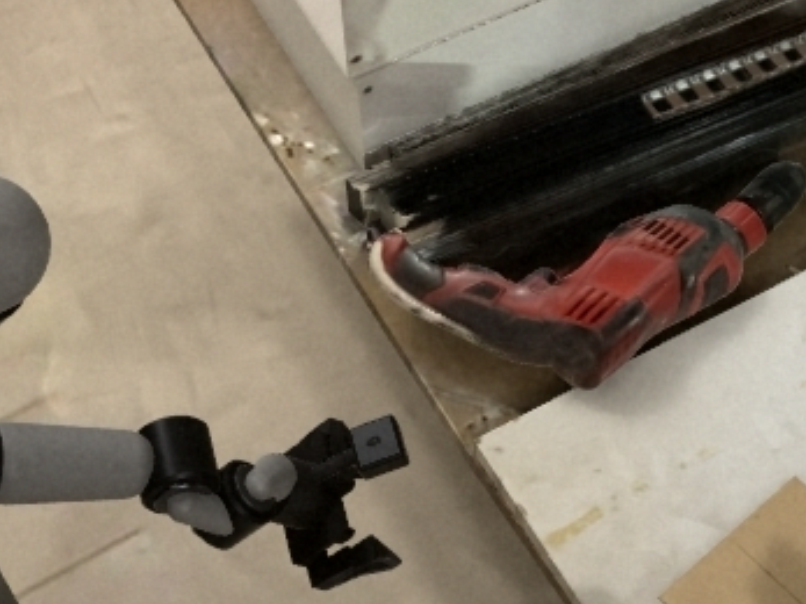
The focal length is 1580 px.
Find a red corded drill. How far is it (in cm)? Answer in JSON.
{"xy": [632, 282], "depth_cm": 117.2}
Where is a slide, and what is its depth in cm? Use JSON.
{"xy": [753, 103], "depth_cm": 130.7}
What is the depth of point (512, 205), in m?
1.274
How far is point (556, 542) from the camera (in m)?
1.100
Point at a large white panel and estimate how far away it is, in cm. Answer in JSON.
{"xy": [651, 493], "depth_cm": 111.9}
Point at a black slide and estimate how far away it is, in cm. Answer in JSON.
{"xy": [544, 231], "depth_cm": 126.0}
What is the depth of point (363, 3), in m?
1.181
